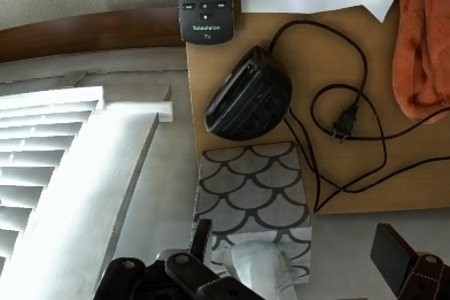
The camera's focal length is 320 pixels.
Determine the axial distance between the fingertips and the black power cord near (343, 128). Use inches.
7.5 inches
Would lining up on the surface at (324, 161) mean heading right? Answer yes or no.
yes
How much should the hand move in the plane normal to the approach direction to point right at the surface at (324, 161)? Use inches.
3.1 inches right, 0.9 inches down
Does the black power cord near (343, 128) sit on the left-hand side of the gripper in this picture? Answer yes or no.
no
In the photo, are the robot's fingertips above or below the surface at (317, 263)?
above
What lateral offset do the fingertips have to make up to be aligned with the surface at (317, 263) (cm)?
7.7 centimeters right
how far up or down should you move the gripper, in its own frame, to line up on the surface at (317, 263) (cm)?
16.2 centimeters down
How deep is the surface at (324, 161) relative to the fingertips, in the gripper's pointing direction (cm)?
23.3 centimeters
